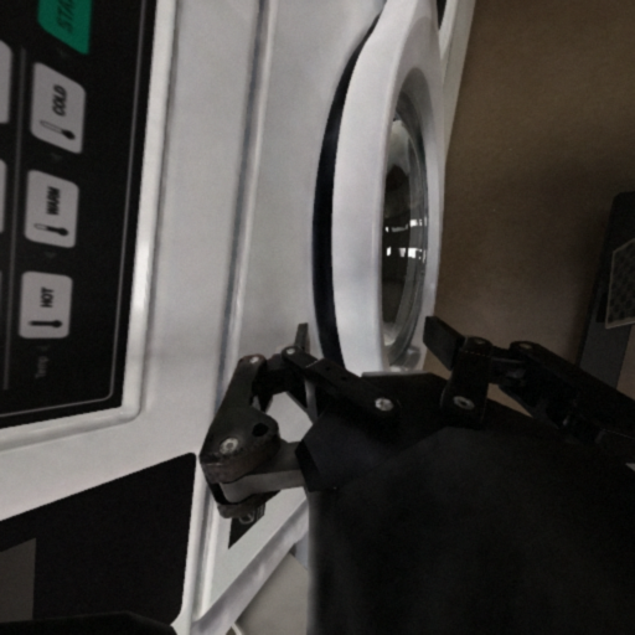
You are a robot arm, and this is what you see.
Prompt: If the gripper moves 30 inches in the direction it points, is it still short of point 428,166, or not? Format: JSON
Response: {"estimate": false}

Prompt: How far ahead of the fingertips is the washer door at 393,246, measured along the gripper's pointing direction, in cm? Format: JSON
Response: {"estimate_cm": 38.6}

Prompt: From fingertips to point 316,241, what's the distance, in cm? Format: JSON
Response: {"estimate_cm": 8.5}

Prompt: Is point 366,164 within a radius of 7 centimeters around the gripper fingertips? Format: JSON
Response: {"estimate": false}

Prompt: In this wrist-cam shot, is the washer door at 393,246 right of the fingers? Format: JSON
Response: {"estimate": true}

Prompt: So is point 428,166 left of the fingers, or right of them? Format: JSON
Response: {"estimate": "right"}

